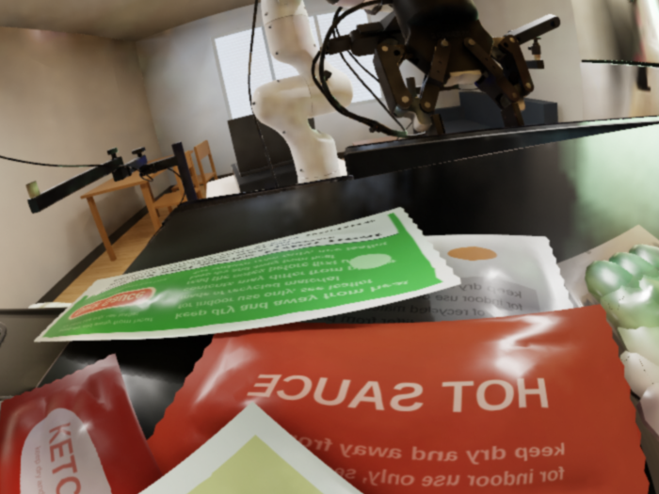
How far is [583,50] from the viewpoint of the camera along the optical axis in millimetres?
1285

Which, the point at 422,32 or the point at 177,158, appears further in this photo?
the point at 177,158

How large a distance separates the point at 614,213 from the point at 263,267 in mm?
106

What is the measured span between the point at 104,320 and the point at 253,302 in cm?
4.1

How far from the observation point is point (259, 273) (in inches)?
2.80

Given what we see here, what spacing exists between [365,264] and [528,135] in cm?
19.4

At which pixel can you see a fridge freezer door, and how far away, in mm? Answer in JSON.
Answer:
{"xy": [619, 17], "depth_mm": 917}

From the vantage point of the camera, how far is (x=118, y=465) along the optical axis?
3.6 cm

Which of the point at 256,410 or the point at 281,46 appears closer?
the point at 256,410

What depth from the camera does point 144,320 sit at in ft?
0.217

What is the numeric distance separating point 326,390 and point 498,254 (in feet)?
0.162

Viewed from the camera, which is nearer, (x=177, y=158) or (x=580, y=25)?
(x=177, y=158)

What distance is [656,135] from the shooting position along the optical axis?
13.6 centimetres

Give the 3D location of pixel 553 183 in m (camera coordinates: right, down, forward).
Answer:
(0.087, -0.021, 0.110)

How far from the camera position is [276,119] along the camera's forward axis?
0.718m

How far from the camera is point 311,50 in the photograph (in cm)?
68.0

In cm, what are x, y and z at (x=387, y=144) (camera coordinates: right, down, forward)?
(4.2, -7.2, 23.0)

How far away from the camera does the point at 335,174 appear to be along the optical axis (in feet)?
2.698
